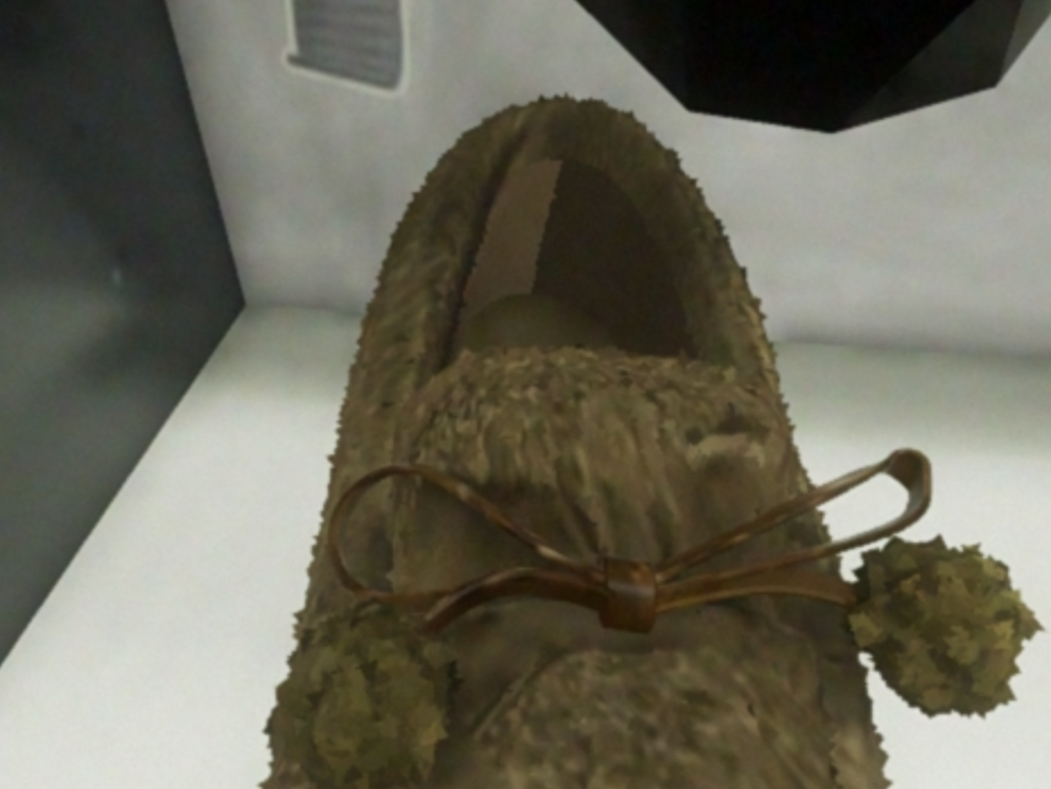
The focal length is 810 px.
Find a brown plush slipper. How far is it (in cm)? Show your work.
Position in the image: (579, 631)
Edge pixels: (307, 586), (994, 711)
Span in pixels = √((994 − 307)² + (711 − 586)²) = 698 px
Real span ≈ 8.7 cm
Distance from the camera = focal length × real span ÷ span in pixels = 810 × 8.7 ÷ 698 = 10.1 cm
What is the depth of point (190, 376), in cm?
24.5
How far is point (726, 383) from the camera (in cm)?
11.0
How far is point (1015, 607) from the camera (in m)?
0.083
